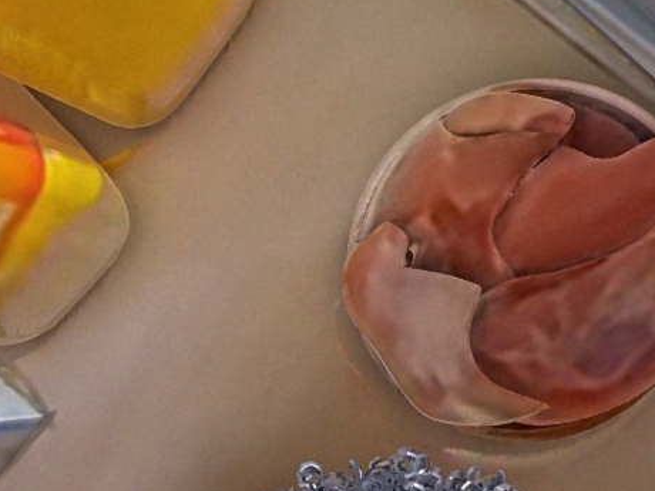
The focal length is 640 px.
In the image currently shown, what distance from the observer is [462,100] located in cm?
27.7

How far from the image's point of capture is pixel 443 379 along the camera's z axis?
0.24 meters

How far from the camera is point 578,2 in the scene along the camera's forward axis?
0.28 m

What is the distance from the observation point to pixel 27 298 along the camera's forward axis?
34.8cm

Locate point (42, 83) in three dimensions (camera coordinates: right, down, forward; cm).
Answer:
(-11.8, -6.6, 31.5)

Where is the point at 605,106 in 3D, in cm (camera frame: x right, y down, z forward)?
(11.2, -5.5, 25.3)

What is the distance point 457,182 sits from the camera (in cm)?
26.3

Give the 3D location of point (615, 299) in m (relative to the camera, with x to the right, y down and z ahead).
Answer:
(0.109, 0.020, 0.226)

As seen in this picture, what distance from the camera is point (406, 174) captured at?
27.2 cm

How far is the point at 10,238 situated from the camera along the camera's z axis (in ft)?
1.03

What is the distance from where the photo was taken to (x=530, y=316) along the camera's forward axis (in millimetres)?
240

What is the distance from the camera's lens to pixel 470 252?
0.26 m
